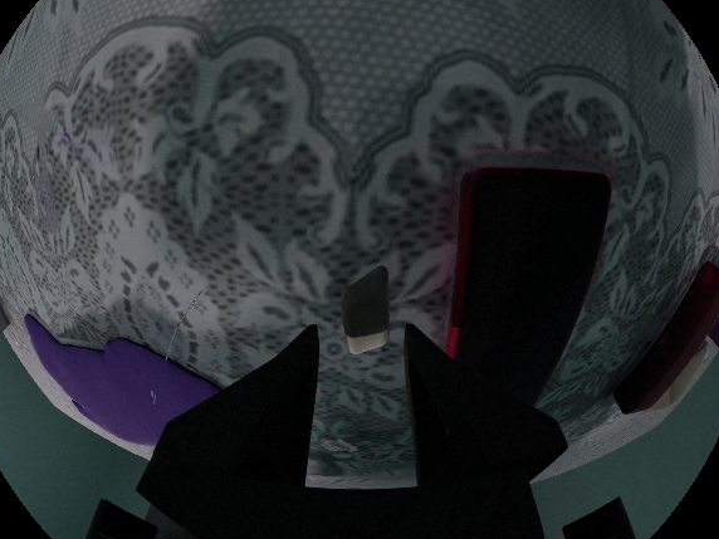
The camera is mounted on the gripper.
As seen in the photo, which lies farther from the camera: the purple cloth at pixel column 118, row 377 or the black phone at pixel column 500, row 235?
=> the purple cloth
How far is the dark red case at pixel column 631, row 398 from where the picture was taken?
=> 0.155 m
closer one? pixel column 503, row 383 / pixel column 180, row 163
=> pixel column 180, row 163
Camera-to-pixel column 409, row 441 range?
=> 0.195 m
